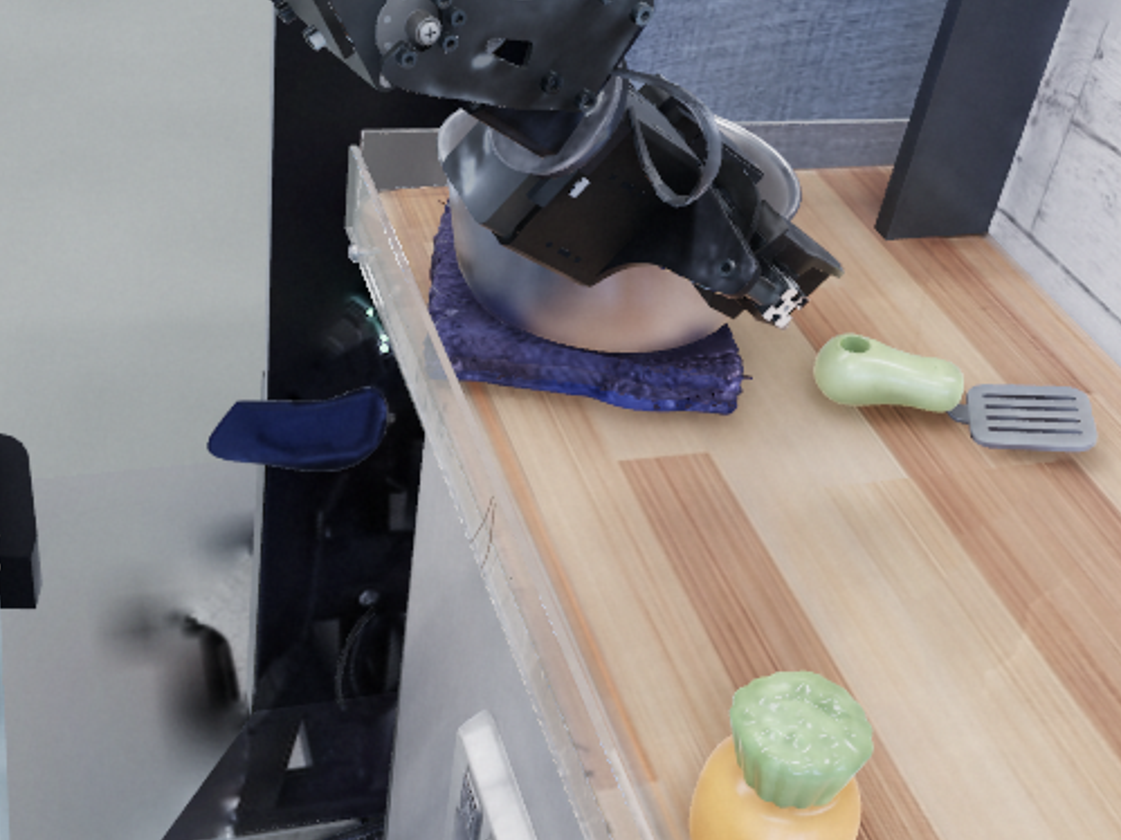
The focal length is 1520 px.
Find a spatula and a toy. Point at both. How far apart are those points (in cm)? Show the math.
Spatula: pixel (848, 362), depth ≈ 49.4 cm
Toy: pixel (780, 820), depth ≈ 33.6 cm
Difference across the image ≈ 11.3 cm
Depth difference = 49.4 - 33.6 = 15.8 cm
Straight-line distance = √(difference across the image² + depth difference²) = √(11.3² + 15.8²) = 19.4 cm
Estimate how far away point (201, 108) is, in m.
1.740
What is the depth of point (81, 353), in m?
1.345
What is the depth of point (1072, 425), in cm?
49.4
